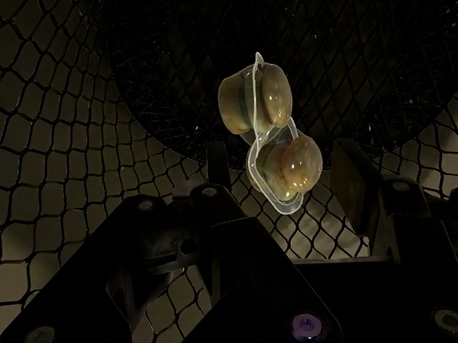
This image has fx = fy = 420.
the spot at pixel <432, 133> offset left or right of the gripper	Right 8 cm.
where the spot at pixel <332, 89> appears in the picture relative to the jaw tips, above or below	Above.
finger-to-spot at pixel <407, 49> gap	7 cm.
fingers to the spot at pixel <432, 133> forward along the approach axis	3 cm.
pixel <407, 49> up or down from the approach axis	Up.
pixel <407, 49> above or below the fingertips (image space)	Above.
